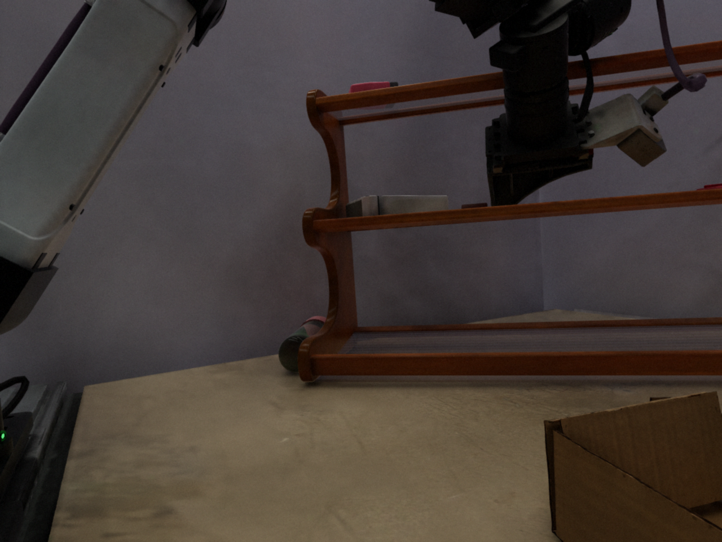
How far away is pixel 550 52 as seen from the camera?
1.421 feet

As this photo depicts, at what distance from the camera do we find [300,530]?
256 mm

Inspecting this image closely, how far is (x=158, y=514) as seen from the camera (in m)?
0.28

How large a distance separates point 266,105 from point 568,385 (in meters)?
0.52

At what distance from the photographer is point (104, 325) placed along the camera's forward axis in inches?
24.30

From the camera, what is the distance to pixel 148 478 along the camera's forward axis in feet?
1.08

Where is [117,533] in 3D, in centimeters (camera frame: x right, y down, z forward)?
(-12.5, 13.5, 26.6)

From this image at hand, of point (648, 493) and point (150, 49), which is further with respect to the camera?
point (150, 49)

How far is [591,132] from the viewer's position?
0.49m

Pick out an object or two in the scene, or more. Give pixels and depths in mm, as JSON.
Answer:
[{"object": "brown wooden rack", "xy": [422, 352], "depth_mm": 568}]

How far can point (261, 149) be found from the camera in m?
0.70

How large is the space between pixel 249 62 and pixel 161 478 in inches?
22.00

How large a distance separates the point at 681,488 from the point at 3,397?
602 mm

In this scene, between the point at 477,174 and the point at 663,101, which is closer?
the point at 663,101

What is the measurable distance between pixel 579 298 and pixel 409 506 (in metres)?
0.68

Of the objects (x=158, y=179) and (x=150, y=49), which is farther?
(x=158, y=179)

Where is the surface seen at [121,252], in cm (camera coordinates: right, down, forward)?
(-29.2, -2.3, 62.9)

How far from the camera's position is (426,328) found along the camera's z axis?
647 mm
